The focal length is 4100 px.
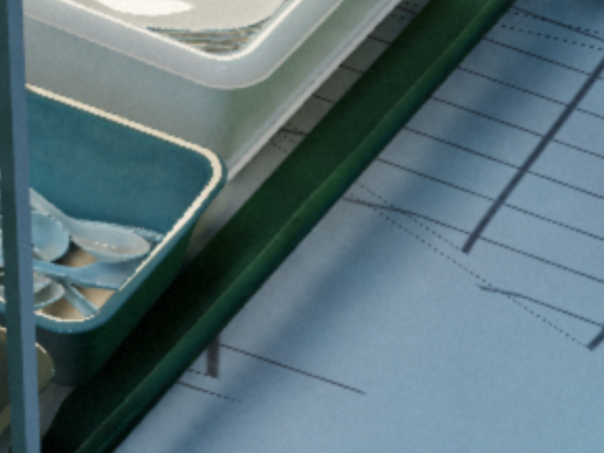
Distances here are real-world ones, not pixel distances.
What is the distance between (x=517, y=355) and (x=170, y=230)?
0.897 feet

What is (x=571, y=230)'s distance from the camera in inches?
122.96

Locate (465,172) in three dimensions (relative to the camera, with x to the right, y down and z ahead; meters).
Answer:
(0.126, -0.042, 3.173)

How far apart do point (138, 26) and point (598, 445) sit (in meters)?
0.468

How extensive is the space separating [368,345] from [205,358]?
0.397 ft

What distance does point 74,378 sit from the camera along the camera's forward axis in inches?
116.96

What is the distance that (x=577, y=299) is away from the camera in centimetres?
306.5

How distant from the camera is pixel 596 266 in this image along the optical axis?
309.3 centimetres

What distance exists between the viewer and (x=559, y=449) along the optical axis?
2.945 m

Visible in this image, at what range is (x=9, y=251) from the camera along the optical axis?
259.7 cm

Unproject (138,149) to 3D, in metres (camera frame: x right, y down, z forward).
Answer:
(-0.122, -0.058, 3.062)

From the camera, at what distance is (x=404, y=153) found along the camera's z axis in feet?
10.460

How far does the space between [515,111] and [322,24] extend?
170mm

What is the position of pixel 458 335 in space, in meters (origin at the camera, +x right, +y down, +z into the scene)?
(0.116, 0.080, 3.034)

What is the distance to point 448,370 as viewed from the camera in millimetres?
3005

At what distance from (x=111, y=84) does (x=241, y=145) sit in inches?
4.36

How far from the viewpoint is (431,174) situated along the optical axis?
3170mm
